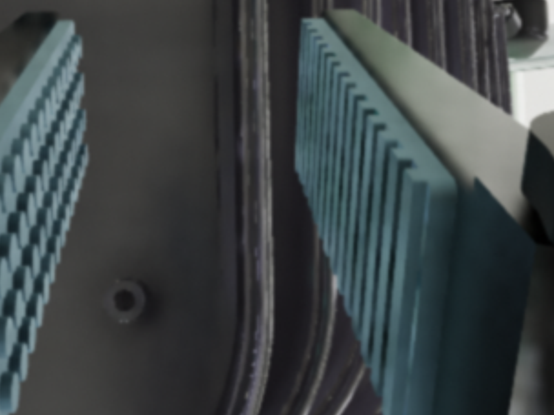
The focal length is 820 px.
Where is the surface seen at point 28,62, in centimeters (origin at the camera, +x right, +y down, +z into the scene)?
(-2.7, -1.6, 8.6)

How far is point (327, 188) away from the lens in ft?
0.309

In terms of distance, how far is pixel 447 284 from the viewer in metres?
0.062

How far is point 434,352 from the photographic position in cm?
6.5

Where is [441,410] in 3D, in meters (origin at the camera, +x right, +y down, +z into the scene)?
(0.012, 0.015, 0.064)

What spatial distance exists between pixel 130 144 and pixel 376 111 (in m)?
0.102

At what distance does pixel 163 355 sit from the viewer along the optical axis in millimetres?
162

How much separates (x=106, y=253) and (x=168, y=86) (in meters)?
0.037

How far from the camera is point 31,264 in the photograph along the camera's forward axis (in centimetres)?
7.3

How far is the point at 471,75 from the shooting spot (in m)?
0.290

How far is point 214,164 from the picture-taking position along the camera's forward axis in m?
0.168

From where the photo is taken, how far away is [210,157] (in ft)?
0.550

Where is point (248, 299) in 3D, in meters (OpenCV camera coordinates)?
(-0.005, 0.016, 0.147)

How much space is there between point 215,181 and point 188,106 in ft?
0.055

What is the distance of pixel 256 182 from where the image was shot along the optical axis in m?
0.145
